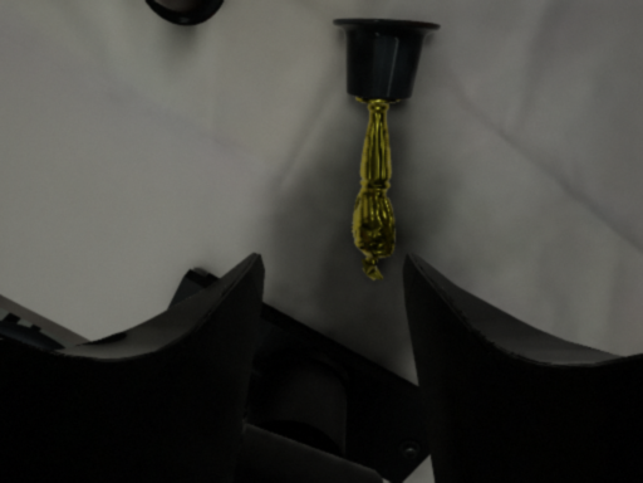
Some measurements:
<question>Work out how far the gold trophy @ column 372, row 47 is from the camera's viewpoint. Use mm. Return JSON.</question>
<answer>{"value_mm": 191}</answer>
<question>Could you figure out which of point column 382, row 375 and point column 99, row 390 is farther away? Return JSON.</question>
<answer>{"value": "point column 382, row 375"}</answer>
<question>need distance point column 364, row 418 to the gold trophy @ column 372, row 47
Use mm. Return JSON.</question>
<answer>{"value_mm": 234}</answer>
<question>Based on this photo, what's the distance between point column 528, row 347 and point column 481, row 389 in mm? Return JSON.</question>
<answer>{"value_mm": 13}</answer>
<question>Depth comparison between point column 481, row 389 and point column 364, row 418: which is farther? Return JSON.</question>
<answer>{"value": "point column 364, row 418"}</answer>
